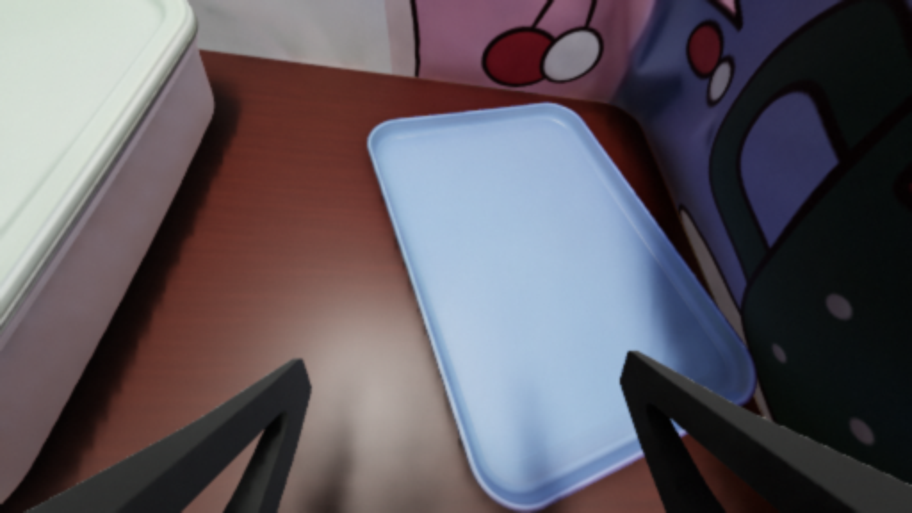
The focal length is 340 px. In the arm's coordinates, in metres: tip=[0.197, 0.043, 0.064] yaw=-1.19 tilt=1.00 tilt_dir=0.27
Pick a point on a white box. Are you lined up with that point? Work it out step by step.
White box: at (75, 310)
Spot straight below the gripper: (429, 407)
Gap right in the picture ≈ -0.184 m
Gap up in the picture ≈ 0.041 m
Picture right, in the arm's axes = (cos(yaw), sin(yaw)) = (cos(-1.19), sin(-1.19)) = (0.372, -0.928)
Picture up, in the arm's axes = (-sin(yaw), cos(yaw)) = (0.928, 0.372)
Move = gap right · picture right + gap up · picture up = -0.184 · (0.372, -0.928) + 0.041 · (0.928, 0.372) = (-0.030, 0.186) m
Target = tip + move = (0.197, 0.043) + (-0.030, 0.186) = (0.167, 0.229) m
Distance to move = √((-0.030)² + 0.186²) = 0.188 m
Lined up (within 0.02 m)? 0.188 ≥ 0.02, so no
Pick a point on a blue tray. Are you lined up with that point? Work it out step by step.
Blue tray: at (483, 195)
Spot straight below the gripper: (429, 407)
Gap right in the picture ≈ 0.043 m
Gap up in the picture ≈ 0.172 m
Picture right, in the arm's axes = (cos(yaw), sin(yaw)) = (cos(-1.19), sin(-1.19)) = (0.372, -0.928)
Picture up, in the arm's axes = (-sin(yaw), cos(yaw)) = (0.928, 0.372)
Move = gap right · picture right + gap up · picture up = 0.043 · (0.372, -0.928) + 0.172 · (0.928, 0.372) = (0.176, 0.024) m
Target = tip + move = (0.197, 0.043) + (0.176, 0.024) = (0.373, 0.067) m
Distance to move = √(0.176² + 0.024²) = 0.178 m
Lined up (within 0.02 m)? 0.178 ≥ 0.02, so no
